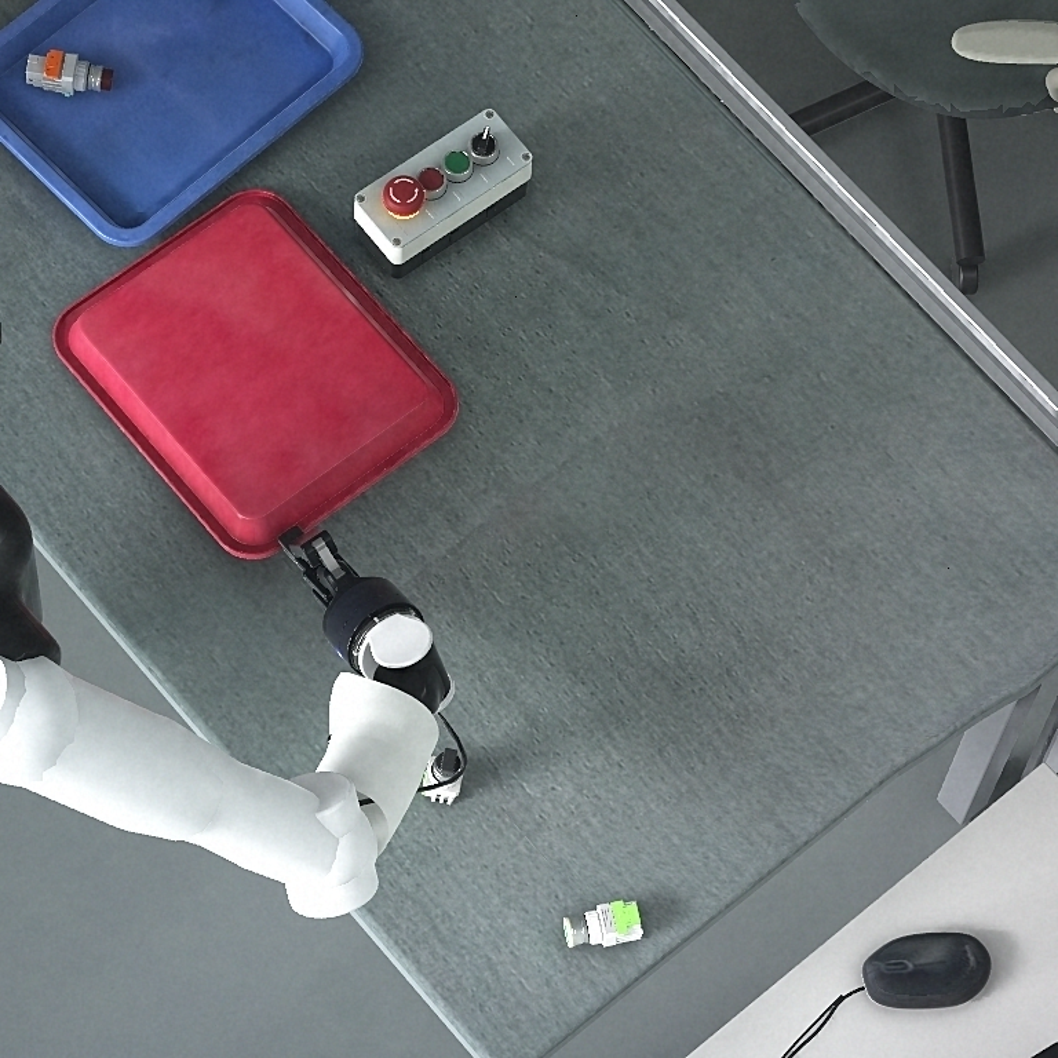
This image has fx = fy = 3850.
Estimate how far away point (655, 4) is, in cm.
368.7
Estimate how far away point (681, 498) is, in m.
3.458
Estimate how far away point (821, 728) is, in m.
3.376
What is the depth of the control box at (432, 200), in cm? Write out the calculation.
Physical size ≈ 17.1 cm
Edges: (365, 244), (522, 142)
Size in pixels = √((522 − 365)² + (244 − 142)²) = 187 px
Depth = focal length × physical size / size in pixels = 3850 × 17.1 / 187 = 352.1 cm
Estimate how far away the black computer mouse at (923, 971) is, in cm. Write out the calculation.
Physical size ≈ 11.3 cm
Edges: (862, 971), (990, 971)
Size in pixels = 990 − 862 = 128 px
Depth = focal length × physical size / size in pixels = 3850 × 11.3 / 128 = 339.9 cm
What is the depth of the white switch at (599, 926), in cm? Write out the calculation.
Physical size ≈ 6.4 cm
Edges: (565, 934), (638, 917)
Size in pixels = √((638 − 565)² + (934 − 917)²) = 75 px
Depth = focal length × physical size / size in pixels = 3850 × 6.4 / 75 = 328.5 cm
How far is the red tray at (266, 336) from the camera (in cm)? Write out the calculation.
Physical size ≈ 25.7 cm
Edges: (150, 461), (359, 281)
Size in pixels = √((359 − 150)² + (461 − 281)²) = 276 px
Depth = focal length × physical size / size in pixels = 3850 × 25.7 / 276 = 358.5 cm
